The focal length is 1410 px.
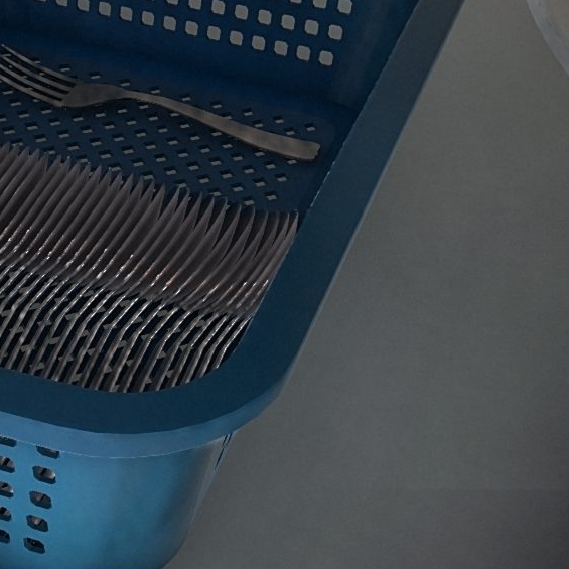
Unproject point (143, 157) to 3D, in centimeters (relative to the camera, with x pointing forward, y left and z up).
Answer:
(64.9, 6.5, 5.8)

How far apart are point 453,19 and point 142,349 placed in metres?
0.177

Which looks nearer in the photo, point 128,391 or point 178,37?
point 128,391

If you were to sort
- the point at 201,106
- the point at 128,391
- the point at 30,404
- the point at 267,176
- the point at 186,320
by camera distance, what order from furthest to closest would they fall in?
the point at 201,106 > the point at 267,176 > the point at 186,320 > the point at 128,391 > the point at 30,404

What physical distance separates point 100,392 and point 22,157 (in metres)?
0.230

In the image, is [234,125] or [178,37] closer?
[234,125]

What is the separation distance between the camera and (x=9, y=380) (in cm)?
36.9

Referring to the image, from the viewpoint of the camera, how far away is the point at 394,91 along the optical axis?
0.502 m

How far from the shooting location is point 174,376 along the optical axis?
1.656ft

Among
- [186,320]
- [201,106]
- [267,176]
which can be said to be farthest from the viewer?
[201,106]

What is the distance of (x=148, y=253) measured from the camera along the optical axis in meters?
0.541

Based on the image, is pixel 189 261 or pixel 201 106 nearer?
pixel 189 261

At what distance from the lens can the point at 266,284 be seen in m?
0.535

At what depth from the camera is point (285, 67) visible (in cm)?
70.4

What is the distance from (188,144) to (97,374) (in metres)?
0.184

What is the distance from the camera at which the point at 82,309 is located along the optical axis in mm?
527

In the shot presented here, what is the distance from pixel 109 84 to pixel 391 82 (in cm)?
21.7

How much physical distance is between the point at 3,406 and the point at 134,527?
8.1cm

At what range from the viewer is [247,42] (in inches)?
27.73

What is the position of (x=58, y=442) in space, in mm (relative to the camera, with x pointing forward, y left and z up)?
(362, 58, -41)

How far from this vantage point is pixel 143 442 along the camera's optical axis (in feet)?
1.178

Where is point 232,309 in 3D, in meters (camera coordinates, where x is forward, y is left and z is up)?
(0.560, 0.021, -0.010)

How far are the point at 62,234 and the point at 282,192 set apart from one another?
12.2 cm
